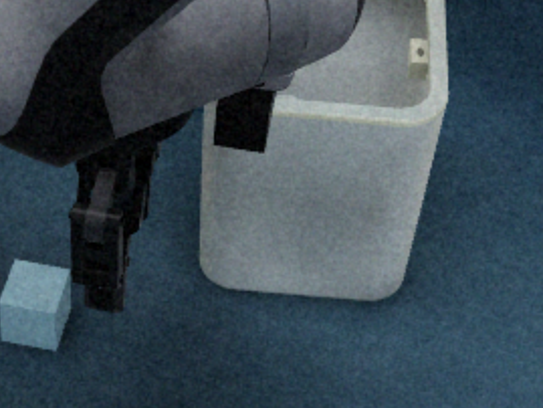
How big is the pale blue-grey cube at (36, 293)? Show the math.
Actual size ~ 5.0 cm
Edges: (27, 344), (42, 265)
Apparent size = sqrt((42 - 27)**2 + (344 - 265)**2) = 80 px
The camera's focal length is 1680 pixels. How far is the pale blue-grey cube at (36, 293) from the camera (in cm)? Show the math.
Distance from the camera = focal length * actual size / apparent size = 1680 * 5.0 / 80 = 105.0 cm
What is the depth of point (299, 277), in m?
1.061
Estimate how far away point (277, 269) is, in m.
1.056
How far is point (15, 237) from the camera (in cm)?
109.2
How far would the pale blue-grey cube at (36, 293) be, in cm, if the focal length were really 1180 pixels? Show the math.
Distance from the camera = focal length * actual size / apparent size = 1180 * 5.0 / 80 = 73.8 cm
